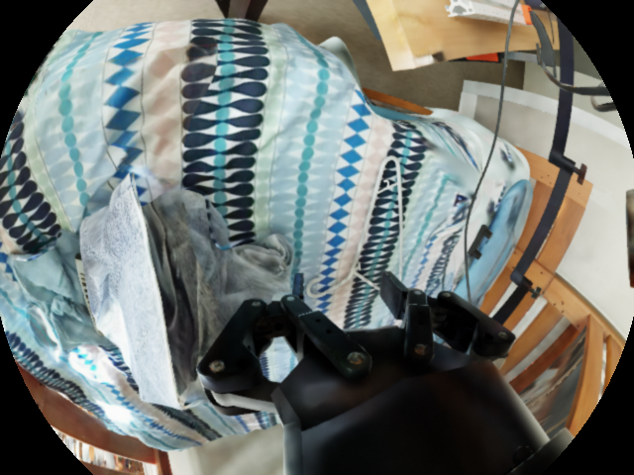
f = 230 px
What's nearer the camera in this picture, the surface at (201, 263) or the surface at (274, 445)?

The surface at (201, 263)

Given the surface at (321, 21) and the surface at (153, 219), return the one farther from the camera.

The surface at (321, 21)

Report the depth value at the surface at (273, 318). Use cm.

11.1 cm

Please estimate how far the surface at (540, 164) lies from the surface at (273, 318). Use cm.

138.3 cm

Is the surface at (540, 164) farther from the camera than the surface at (190, 197), or is it the other way around?

The surface at (540, 164)

